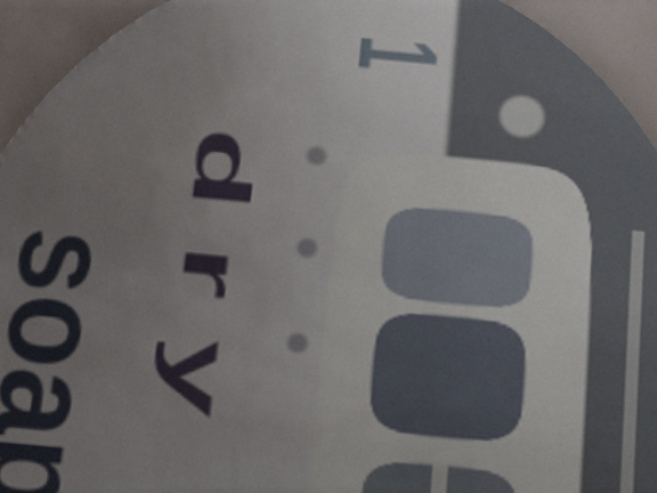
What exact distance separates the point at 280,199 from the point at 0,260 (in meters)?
0.01

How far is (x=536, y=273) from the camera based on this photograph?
46 millimetres

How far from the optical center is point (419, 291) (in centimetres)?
4.6

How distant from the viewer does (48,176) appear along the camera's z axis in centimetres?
4.8

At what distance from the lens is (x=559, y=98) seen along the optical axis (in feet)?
0.16

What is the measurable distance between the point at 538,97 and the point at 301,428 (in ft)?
0.06

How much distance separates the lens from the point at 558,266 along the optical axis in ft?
0.15

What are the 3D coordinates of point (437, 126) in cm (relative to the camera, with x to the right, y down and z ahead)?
(0.5, -0.6, 4.8)

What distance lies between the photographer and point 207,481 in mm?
45

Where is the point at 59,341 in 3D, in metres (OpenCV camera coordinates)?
(-0.012, 0.004, 0.046)

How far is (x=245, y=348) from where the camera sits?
0.05 metres

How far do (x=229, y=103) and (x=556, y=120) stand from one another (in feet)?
0.05

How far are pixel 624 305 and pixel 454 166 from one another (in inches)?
0.40

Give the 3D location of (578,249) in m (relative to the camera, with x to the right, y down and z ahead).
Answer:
(0.012, 0.000, 0.047)

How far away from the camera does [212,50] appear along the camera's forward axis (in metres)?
0.05

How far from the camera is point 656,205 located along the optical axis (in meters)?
0.05
